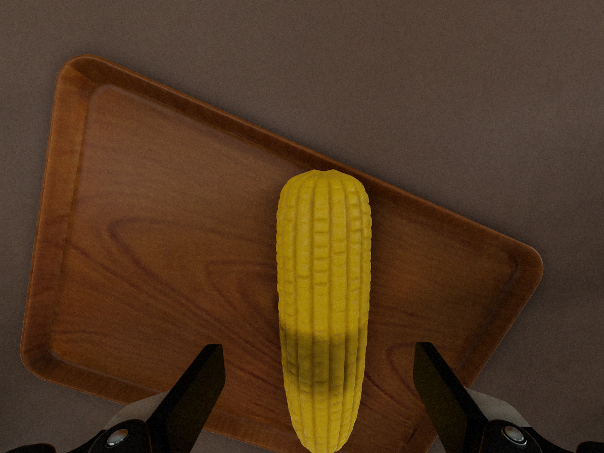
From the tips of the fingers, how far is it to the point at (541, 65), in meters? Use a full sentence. The gap between the jaw tips and the point at (541, 65) is about 0.203 m.
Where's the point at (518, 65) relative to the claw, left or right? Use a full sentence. Relative to the end effector, the point at (518, 65) falls on the right.
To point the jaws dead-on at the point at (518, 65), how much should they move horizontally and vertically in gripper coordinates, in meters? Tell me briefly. Go 0.116 m right and 0.147 m up.
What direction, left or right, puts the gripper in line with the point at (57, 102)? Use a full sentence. The side of the gripper that the point at (57, 102) is on is the left.
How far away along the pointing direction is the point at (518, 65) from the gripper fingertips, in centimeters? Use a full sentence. In the gripper's forward direction, the gap from the tips to the point at (518, 65) measures 5.2 cm.
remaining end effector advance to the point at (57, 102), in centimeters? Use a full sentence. The fingertips would draw even with the point at (57, 102) after a forward move of 3.5 cm.
